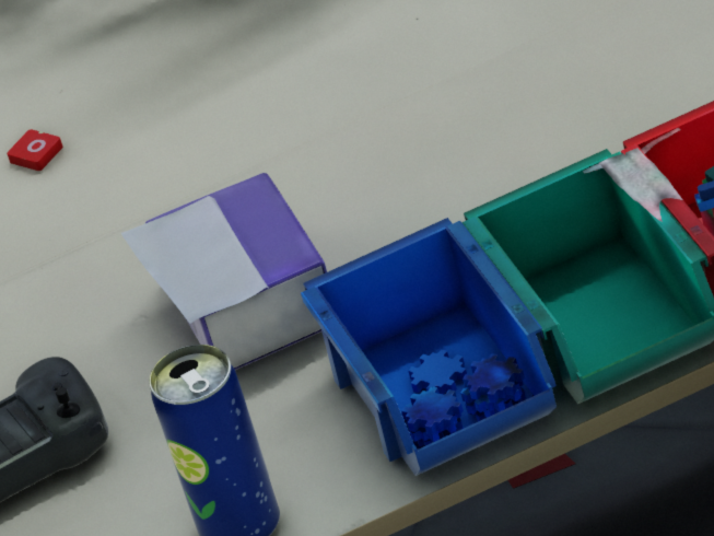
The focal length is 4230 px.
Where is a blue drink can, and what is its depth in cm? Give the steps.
Position in the image: (179, 392)
Edge pixels: (174, 461), (255, 434)
Size in pixels = √((255 - 174)² + (461 - 434)²) = 85 px
Real size ≈ 5.7 cm
Depth = focal length · real size / size in pixels = 4230 · 5.7 / 85 = 283.7 cm
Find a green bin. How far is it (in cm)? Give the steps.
Position in the image: (574, 267)
Edge pixels: (529, 309), (682, 226)
Size in pixels = √((682 - 529)² + (309 - 226)²) = 174 px
Real size ≈ 12.2 cm
Depth = focal length · real size / size in pixels = 4230 · 12.2 / 174 = 296.6 cm
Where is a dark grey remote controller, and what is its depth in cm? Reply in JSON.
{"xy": [27, 441], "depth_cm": 295.3}
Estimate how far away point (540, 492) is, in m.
3.956
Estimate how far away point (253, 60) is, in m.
3.267
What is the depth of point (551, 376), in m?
2.849
